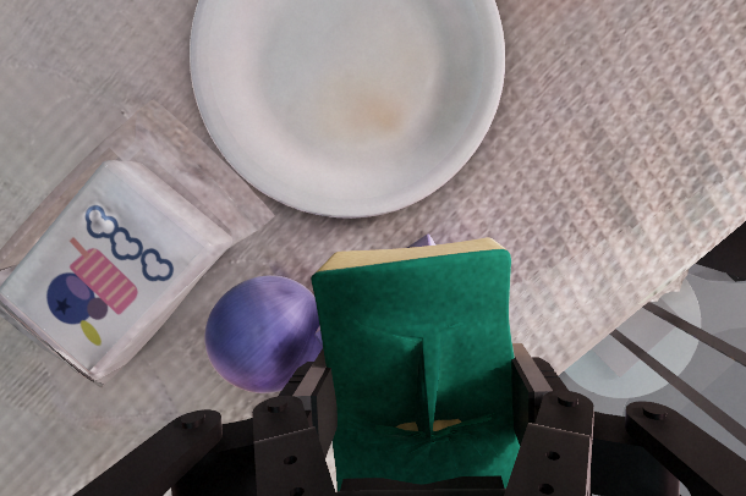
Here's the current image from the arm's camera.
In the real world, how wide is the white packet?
Approximately 9.0 cm.
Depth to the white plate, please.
Its depth is about 24.2 cm.
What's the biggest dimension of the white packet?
around 14.5 cm
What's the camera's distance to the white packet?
That's 22.9 cm.
